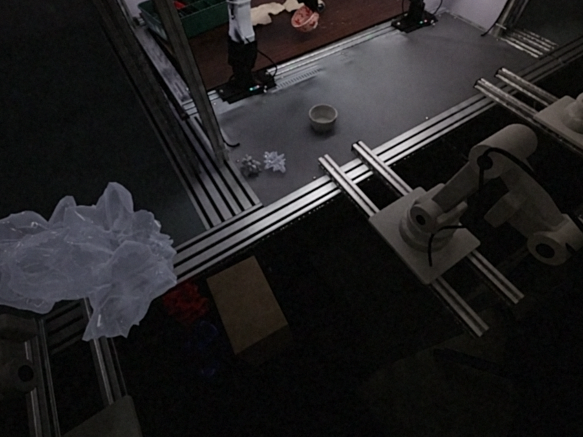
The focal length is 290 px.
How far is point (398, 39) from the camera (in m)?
1.182
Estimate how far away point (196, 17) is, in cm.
115.8
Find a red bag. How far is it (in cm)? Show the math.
Position in the image: (185, 314)
Edge pixels: (172, 291), (202, 318)
Span in pixels = √((202 − 172)² + (318 − 291)²) = 40 px
Physical span ≈ 8.5 cm
Depth = focal length × physical span ÷ span in pixels = 290 × 8.5 ÷ 40 = 61.6 cm
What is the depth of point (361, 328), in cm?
130.3
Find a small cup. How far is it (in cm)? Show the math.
Position in the image: (320, 121)
Edge pixels: (323, 104), (323, 132)
Span in pixels = 132 − 104 = 28 px
Physical span ≈ 8.9 cm
Depth = focal length × physical span ÷ span in pixels = 290 × 8.9 ÷ 28 = 92.2 cm
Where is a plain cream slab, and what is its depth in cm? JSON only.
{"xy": [256, 17], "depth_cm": 128.7}
